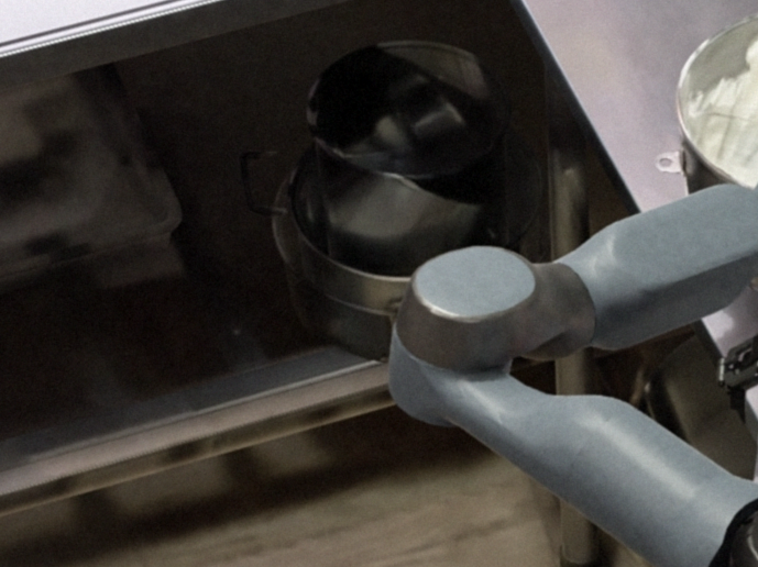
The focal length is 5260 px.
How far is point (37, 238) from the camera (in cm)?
550.2
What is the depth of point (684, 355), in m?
5.153
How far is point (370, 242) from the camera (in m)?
5.326
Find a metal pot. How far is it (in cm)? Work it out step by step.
Pixel: (413, 225)
Endpoints: (319, 172), (505, 141)
Size in the image = sqrt((505 - 319)**2 + (172 - 141)**2) = 189 px
Physical size ~ 19.5 cm
Distance from the camera = focal length * physical size / size in the image = 5260 * 19.5 / 189 = 542.7 cm
